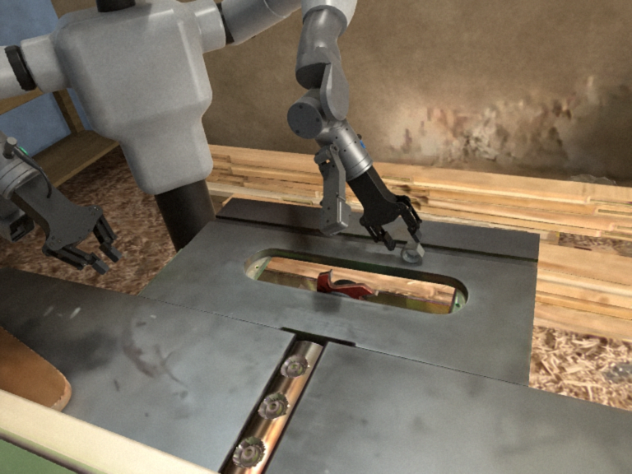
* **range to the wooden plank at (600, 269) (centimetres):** 167.3
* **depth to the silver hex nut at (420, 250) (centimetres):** 80.0
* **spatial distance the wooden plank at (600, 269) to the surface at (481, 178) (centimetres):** 57.2
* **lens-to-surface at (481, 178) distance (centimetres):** 200.7
